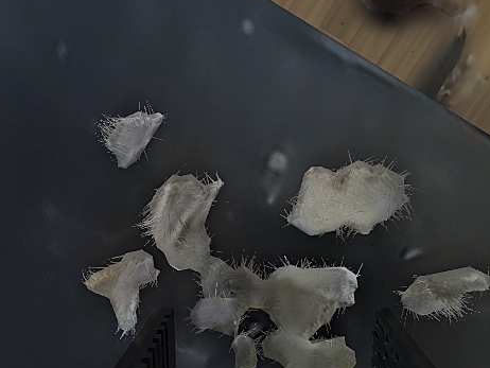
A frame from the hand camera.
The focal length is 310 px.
Q: State the distance between the gripper fingertips and the point at <225, 325>.
a. 2 centimetres b. 1 centimetre
A: a
Q: How far in the gripper's pointing direction does the point at <318, 185> lie beyond the fingertips? No need to be exact.
A: 1 centimetre.
Q: what in-plane offset gets the end effector aligned with the point at <228, 278> in the wrist cam view
No need to be exact.
A: 2 centimetres to the left / 2 centimetres up.
Q: Would the gripper have to move left or right to meet the point at <318, 185>?
a. left b. right
A: b
